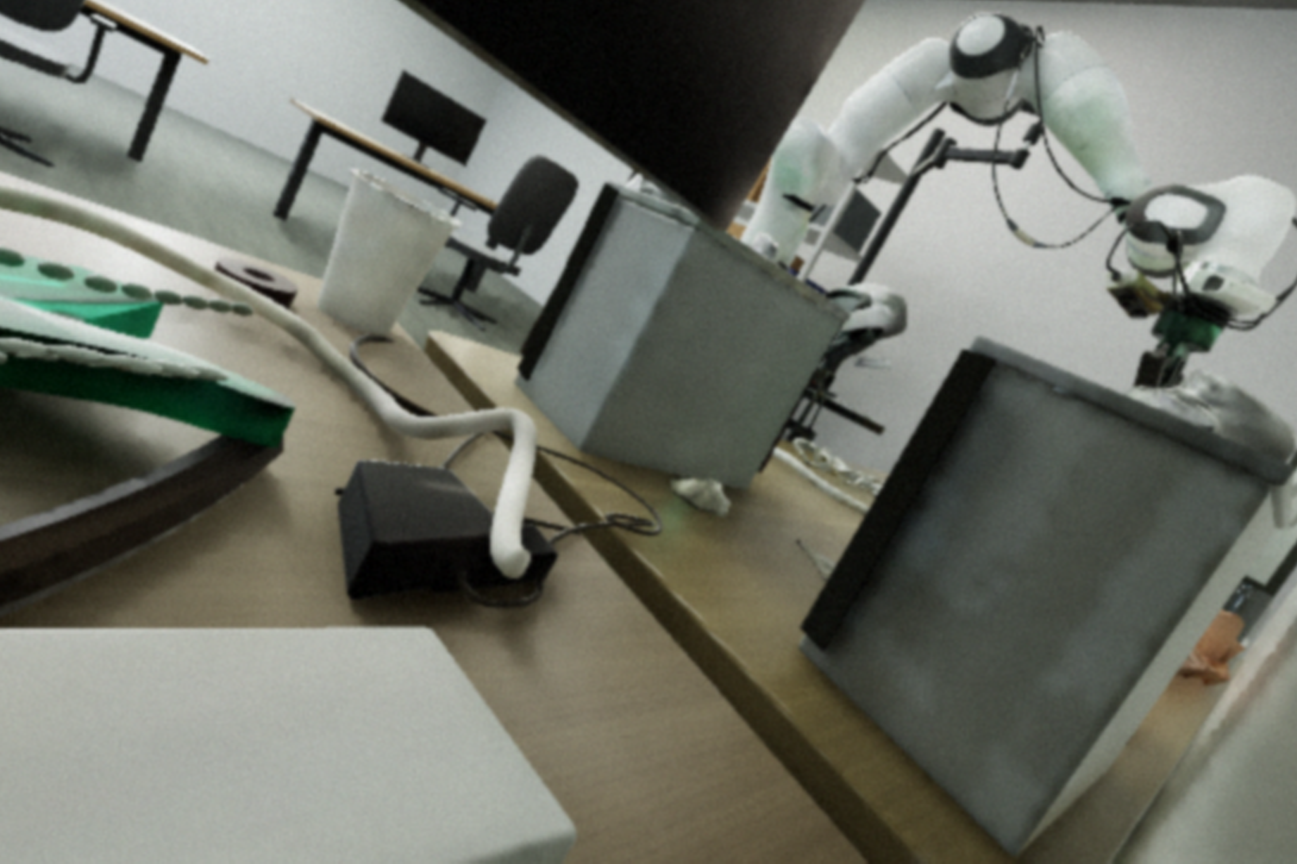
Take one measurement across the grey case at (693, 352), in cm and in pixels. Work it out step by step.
Physical span ≈ 26.2 cm
Edge pixels: (557, 283), (799, 406)
Apparent span = √((799 - 557)² + (406 - 283)²) = 271 px
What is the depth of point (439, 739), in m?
0.141
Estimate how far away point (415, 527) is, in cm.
25.6
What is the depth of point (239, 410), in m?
0.256
